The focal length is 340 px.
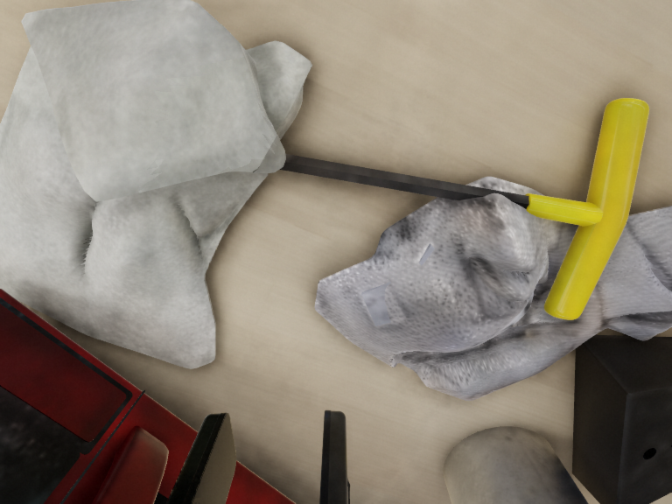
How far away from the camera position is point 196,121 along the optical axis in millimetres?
140

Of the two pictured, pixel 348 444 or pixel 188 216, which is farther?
pixel 348 444

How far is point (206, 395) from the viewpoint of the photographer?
0.934ft

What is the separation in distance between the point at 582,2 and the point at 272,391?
32.7 cm

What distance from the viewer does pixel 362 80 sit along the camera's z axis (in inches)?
7.81

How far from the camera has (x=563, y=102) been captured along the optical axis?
20.2 cm

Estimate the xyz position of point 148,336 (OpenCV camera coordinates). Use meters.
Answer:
(-0.136, 0.061, 0.247)

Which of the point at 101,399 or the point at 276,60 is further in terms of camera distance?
the point at 101,399

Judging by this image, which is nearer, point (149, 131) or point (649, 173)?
point (149, 131)

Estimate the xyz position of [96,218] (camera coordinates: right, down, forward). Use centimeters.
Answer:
(-13.3, -1.9, 19.0)

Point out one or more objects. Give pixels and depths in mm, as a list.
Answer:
- white cloth [83, 242]: 217 mm
- large yellow hex key [605, 211]: 198 mm

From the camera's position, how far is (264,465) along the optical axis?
31.4cm

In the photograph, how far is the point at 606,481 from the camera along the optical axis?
26.5 cm

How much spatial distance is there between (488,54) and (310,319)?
0.673 feet

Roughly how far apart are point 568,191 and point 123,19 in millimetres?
253

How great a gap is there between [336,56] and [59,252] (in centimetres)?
20.8

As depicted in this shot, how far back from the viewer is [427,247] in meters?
0.203

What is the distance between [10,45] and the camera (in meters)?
0.193
